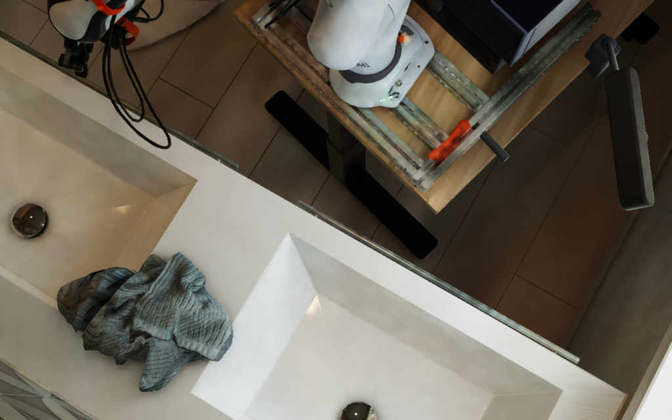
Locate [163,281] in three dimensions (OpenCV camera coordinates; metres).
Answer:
(-0.296, 0.122, 1.519)

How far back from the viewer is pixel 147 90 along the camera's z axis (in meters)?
2.62

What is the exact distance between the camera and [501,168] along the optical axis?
2536 mm

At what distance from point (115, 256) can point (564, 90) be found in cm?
146.0

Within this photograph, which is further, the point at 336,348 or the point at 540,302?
the point at 540,302

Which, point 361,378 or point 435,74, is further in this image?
point 435,74

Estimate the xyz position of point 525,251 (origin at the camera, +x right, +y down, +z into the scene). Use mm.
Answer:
(532, 115, 2479)

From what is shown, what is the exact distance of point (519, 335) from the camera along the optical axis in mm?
1551

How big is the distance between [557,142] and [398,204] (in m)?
0.52

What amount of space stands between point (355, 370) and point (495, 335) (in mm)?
283

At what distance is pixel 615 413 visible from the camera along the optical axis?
1515 millimetres

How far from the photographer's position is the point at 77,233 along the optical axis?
1.75 m

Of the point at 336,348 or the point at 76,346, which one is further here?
the point at 336,348

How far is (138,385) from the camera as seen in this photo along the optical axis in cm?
155.0

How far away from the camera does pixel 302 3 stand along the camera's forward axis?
1836 millimetres

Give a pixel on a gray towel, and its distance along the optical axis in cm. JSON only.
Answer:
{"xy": [144, 306], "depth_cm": 148.9}

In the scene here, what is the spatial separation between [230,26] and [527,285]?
115.9 cm

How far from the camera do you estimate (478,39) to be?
1.76 m
